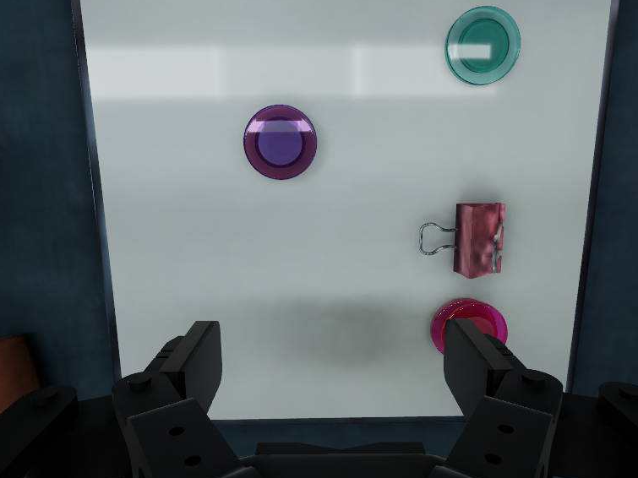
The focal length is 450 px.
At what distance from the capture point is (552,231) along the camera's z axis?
0.681 feet

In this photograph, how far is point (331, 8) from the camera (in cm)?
18.7

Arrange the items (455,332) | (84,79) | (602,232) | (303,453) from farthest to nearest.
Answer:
(602,232)
(84,79)
(455,332)
(303,453)

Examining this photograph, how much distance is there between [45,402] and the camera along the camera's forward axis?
9.5 cm

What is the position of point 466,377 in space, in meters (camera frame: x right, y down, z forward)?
(0.041, 0.039, 0.126)

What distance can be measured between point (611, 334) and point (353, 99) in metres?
0.173

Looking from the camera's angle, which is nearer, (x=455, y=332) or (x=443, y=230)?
(x=455, y=332)

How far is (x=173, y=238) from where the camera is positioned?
0.206 m

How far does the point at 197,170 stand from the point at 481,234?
0.128 m

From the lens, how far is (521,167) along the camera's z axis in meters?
0.201

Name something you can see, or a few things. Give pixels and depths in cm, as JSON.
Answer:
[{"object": "pink binder clip", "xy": [477, 239], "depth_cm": 19.5}, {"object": "teal disc", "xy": [470, 55], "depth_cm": 18.4}]

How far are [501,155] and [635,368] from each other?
13.4 centimetres

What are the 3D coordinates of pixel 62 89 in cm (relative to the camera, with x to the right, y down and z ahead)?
(-11.3, -6.6, 19.8)

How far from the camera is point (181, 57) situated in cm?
19.0

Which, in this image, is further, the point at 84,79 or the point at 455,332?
the point at 84,79

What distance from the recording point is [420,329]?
21.7 centimetres

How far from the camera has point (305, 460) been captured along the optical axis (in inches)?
3.09
